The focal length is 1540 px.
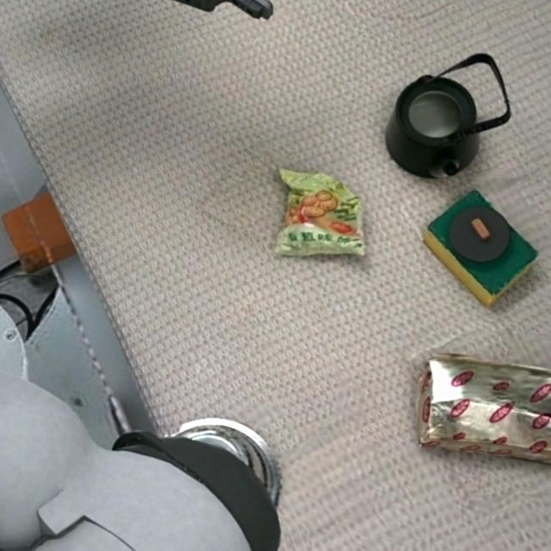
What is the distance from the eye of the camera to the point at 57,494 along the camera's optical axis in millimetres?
881

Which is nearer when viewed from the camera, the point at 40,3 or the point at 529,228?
the point at 529,228

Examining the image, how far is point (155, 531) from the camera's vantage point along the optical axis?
87.3cm

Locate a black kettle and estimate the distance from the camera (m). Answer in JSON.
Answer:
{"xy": [447, 120], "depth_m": 1.558}

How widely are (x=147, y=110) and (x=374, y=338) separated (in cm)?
34.0

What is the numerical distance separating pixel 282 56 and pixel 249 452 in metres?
0.445

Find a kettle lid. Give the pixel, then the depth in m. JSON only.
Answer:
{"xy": [485, 231], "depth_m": 1.464}

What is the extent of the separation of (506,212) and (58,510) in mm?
757

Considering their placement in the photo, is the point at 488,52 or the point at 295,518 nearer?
the point at 295,518

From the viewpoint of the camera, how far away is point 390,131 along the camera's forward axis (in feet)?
5.018

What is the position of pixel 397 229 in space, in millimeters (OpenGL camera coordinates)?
(120, 45, -1516)

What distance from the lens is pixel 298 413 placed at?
1.440 metres

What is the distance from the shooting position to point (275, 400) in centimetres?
144.6

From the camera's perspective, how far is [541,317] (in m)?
1.473

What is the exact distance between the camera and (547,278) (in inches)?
58.64

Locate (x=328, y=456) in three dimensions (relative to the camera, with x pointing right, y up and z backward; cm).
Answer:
(4.9, -16.7, -142.1)

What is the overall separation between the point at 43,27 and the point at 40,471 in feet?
2.758

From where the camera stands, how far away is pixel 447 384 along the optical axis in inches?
55.32

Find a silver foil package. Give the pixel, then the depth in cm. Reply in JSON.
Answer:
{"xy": [461, 395], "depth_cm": 139.7}
